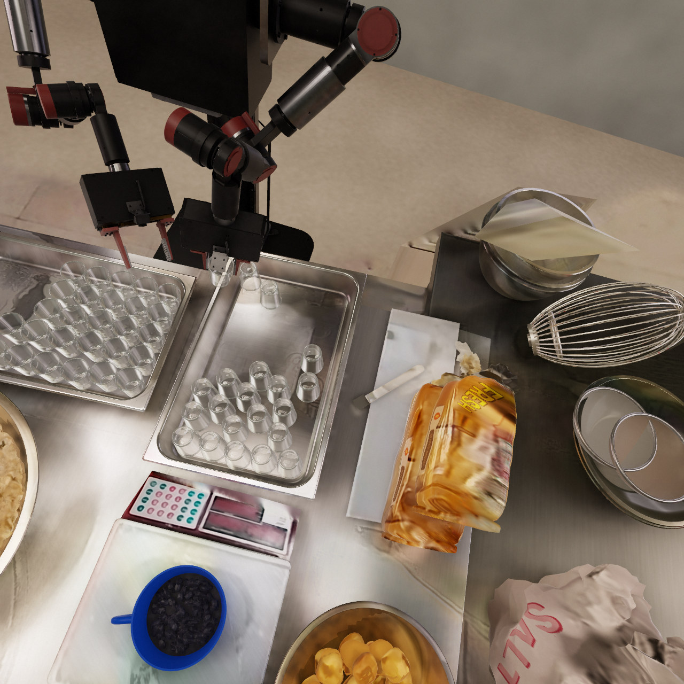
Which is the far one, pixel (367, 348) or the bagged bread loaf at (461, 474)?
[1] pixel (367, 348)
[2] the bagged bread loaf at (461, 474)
[1] pixel (367, 348)
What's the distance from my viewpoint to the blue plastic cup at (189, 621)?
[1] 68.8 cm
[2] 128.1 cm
[1] 68.8 cm
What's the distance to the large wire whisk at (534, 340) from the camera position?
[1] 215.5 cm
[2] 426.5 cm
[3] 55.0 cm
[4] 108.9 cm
[4] 108.9 cm
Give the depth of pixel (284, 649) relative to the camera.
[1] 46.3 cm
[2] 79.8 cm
[2] 79.8 cm
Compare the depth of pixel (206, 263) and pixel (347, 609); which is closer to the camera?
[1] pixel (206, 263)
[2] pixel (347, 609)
[2] pixel (347, 609)
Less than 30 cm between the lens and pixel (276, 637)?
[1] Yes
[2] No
[2] No
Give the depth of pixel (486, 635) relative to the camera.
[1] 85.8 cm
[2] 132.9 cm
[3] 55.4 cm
[1] 85.8 cm
